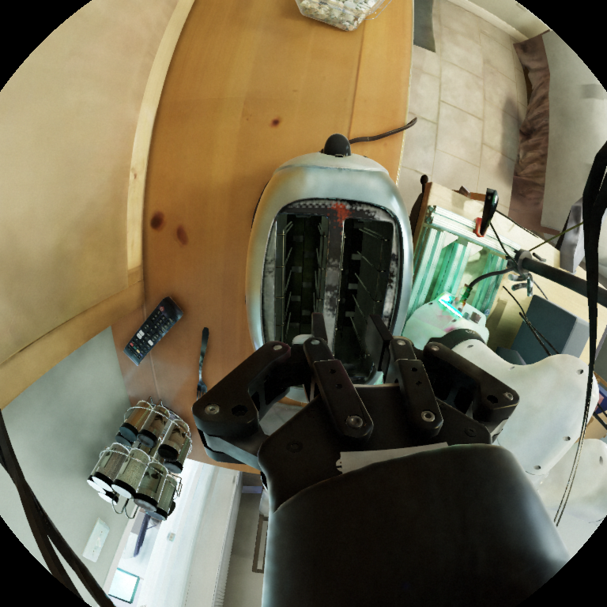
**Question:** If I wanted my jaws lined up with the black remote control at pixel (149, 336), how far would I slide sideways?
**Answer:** The TCP must translate sideways to align with the black remote control at pixel (149, 336), by 30.2 centimeters to the left.

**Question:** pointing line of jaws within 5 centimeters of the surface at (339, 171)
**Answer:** nope

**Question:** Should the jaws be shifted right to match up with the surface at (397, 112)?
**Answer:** yep

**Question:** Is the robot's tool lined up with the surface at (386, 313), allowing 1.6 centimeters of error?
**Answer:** nope

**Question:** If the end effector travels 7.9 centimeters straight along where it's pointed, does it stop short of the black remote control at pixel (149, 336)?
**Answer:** yep

